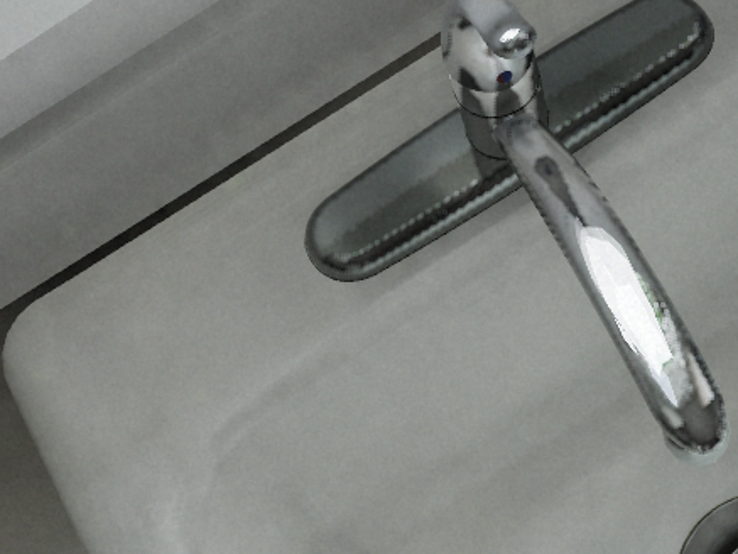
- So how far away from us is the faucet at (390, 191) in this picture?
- approx. 76.3 centimeters
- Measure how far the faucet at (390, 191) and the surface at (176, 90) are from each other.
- approx. 13.4 centimeters
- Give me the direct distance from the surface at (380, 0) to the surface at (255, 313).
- approx. 19.8 centimeters
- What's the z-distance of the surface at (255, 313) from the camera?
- approx. 76.6 centimeters
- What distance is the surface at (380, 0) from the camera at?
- approx. 81.0 centimeters
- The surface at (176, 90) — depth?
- approx. 77.7 centimeters
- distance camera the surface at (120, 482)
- approx. 73.2 centimeters
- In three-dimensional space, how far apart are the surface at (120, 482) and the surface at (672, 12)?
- approx. 39.2 centimeters
